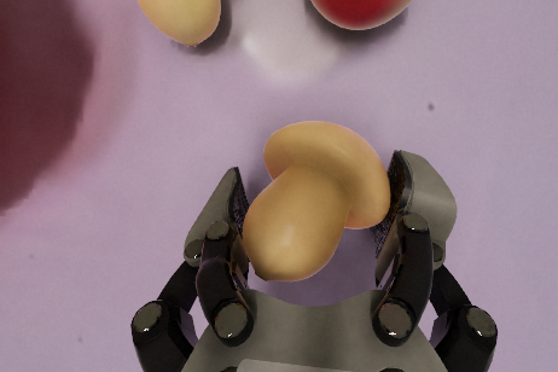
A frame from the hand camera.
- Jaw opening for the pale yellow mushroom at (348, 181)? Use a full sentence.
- A gripper closing on the pale yellow mushroom at (348, 181) needs an opening of about 6.3 cm.
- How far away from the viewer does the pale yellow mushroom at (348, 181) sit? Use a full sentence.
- The estimated depth of the pale yellow mushroom at (348, 181) from the camera is 9.7 cm.
